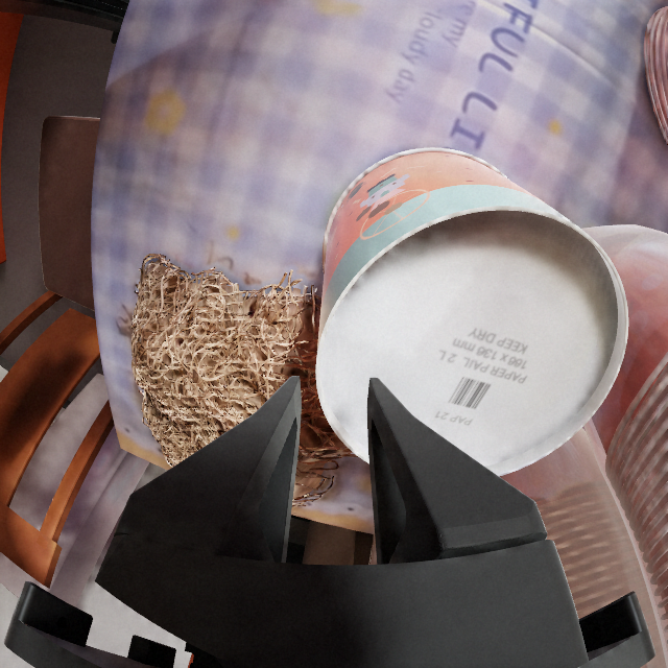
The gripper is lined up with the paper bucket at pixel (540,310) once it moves eight centimetres right and three centimetres up.
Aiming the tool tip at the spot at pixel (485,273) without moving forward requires five centimetres right and four centimetres up.
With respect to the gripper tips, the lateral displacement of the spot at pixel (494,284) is six centimetres right.
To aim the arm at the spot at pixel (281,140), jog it four centimetres left and nine centimetres up.
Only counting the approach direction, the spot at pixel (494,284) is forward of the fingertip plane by one centimetre.
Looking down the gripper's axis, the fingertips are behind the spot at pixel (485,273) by one centimetre.
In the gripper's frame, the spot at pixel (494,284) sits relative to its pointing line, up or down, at four centimetres up.
